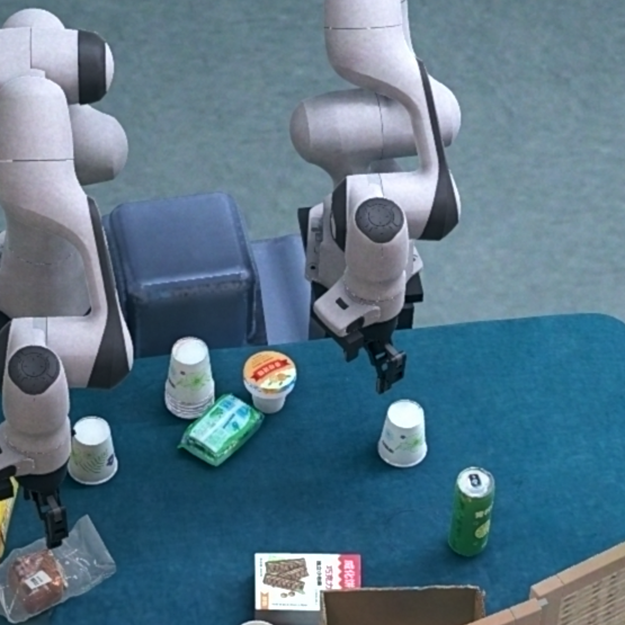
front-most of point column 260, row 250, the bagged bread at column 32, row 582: The bagged bread at column 32, row 582.
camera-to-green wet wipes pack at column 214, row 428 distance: 450 centimeters.
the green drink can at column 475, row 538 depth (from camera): 437 centimeters.
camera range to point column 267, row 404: 455 centimeters.
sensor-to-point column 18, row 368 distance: 395 centimeters.
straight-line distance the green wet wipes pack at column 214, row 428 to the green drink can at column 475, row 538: 43 centimeters.
